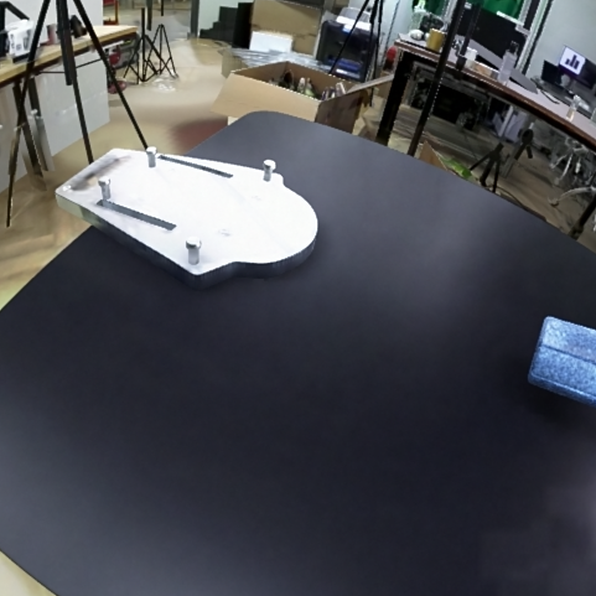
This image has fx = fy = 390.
The 3D distance between the silver metal plate seen at (159, 207) and pixel (552, 454) comes to 42.9 centimeters.
Pixel (517, 381) has a depth from the camera of 32.3 centimeters.
The silver metal plate seen at (159, 207) has a depth from the camera of 35.9 centimeters.
The range from the camera to pixel (552, 454) is 27.5 centimeters.
In terms of distance to the camera, between pixel (291, 210) and pixel (530, 403) the larger belongs to pixel (291, 210).
As for pixel (63, 195) and pixel (556, 264), the farther away is pixel (556, 264).
The camera is separated from pixel (384, 409) by 27.7 centimeters.
